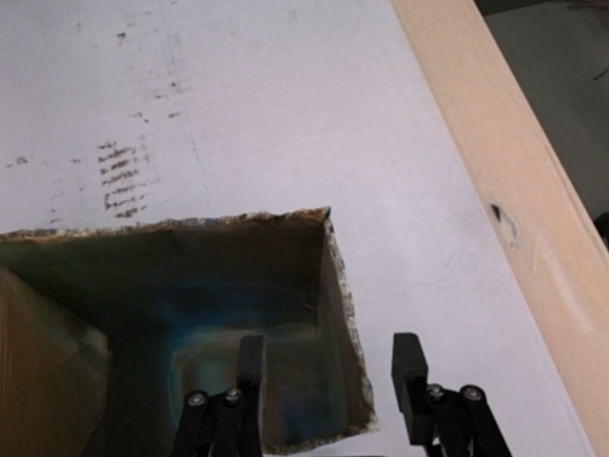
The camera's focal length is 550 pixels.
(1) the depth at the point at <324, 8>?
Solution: 0.502 m
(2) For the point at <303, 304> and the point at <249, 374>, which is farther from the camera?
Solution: The point at <303, 304>
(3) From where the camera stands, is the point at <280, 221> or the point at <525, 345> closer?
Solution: The point at <280, 221>
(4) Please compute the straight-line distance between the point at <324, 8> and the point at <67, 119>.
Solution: 0.248 m
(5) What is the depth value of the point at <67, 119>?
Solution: 0.456 m
